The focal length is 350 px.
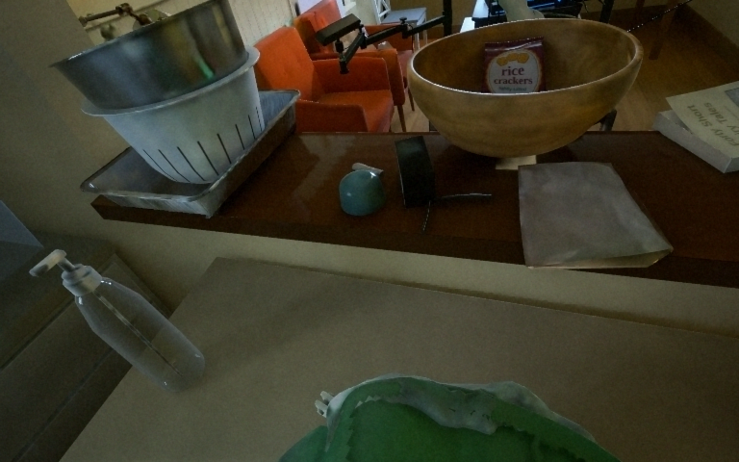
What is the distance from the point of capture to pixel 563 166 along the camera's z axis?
457mm

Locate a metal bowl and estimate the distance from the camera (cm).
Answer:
(217, 42), 45.8 cm

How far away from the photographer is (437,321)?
0.52m

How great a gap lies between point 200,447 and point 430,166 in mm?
455

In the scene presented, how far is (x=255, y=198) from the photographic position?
542 millimetres

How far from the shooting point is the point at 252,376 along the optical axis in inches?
19.79

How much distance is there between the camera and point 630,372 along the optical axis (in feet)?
1.40

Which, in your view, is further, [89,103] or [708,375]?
[89,103]

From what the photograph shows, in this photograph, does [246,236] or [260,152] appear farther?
[246,236]

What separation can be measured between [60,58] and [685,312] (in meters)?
0.98

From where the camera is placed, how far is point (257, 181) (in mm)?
579

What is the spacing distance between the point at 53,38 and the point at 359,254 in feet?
1.91

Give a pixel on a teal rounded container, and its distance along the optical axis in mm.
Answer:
(360,190), 453 mm

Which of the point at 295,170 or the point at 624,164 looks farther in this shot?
the point at 295,170

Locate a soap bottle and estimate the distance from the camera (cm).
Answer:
[150,333], 42.6 cm

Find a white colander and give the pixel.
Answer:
(184, 124)

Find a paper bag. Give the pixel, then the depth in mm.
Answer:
(590, 220), 382 mm

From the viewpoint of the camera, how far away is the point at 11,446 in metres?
0.68

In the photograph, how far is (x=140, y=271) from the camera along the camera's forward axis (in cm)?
89.6

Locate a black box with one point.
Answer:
[412, 162]

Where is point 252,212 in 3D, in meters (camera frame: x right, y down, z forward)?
(-0.171, -0.028, 0.518)

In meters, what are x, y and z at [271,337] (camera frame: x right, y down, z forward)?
(-0.151, 0.164, 0.545)

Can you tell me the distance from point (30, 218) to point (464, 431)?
44.03 inches
